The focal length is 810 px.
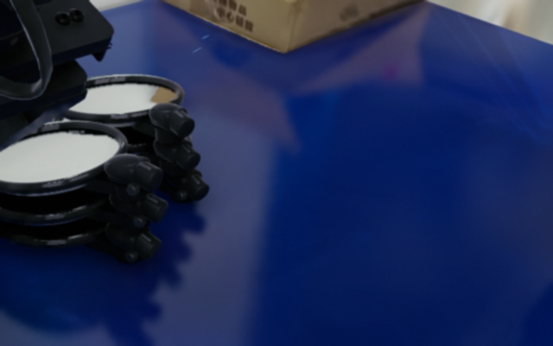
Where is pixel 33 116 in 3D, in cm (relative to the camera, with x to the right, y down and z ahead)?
(-9.1, -2.1, 30.5)

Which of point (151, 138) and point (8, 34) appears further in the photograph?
point (151, 138)

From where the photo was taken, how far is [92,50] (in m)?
0.295

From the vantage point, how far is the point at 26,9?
21.1 cm

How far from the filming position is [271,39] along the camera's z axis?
711mm

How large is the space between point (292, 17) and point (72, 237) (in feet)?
1.130

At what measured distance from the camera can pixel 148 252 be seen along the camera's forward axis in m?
0.425

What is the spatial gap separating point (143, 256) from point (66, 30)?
168mm

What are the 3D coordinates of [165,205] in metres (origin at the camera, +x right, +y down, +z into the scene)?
(-0.057, 0.017, 0.420)

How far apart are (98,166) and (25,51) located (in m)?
0.146

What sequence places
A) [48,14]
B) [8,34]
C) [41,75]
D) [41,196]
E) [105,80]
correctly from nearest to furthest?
[41,75], [8,34], [48,14], [41,196], [105,80]

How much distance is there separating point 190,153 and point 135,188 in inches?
2.75

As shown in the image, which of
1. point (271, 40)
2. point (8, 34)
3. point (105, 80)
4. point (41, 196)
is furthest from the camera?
point (271, 40)

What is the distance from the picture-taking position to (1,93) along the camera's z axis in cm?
24.9

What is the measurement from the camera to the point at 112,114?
0.469 meters

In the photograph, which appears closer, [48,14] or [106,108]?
[48,14]

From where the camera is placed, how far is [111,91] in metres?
0.512

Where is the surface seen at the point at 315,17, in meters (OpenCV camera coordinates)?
(0.035, -0.138, 0.726)

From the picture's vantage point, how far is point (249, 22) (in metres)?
0.717

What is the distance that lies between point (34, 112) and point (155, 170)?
10.6cm

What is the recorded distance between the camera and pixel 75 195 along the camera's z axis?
430mm

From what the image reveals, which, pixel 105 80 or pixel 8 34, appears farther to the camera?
pixel 105 80

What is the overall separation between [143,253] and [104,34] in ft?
0.523
